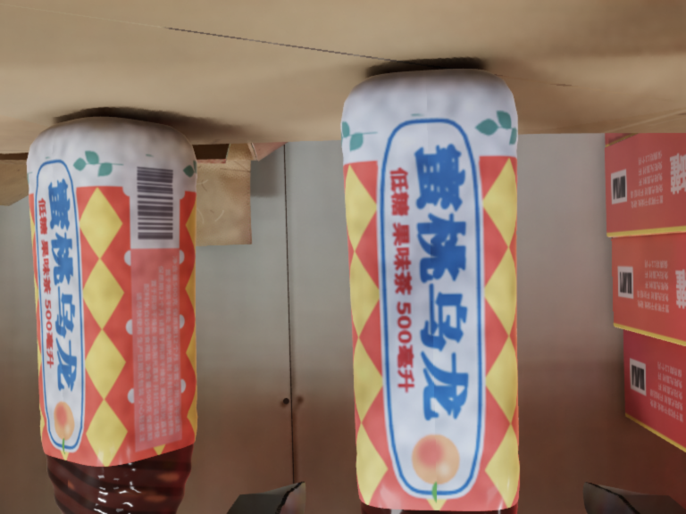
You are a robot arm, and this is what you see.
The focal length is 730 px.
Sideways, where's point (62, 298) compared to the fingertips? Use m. 0.149 metres left
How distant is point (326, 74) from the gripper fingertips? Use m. ~0.141 metres
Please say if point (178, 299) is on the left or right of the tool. left
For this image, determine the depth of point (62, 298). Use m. ~0.296 metres
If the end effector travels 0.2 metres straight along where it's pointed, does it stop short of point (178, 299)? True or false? false
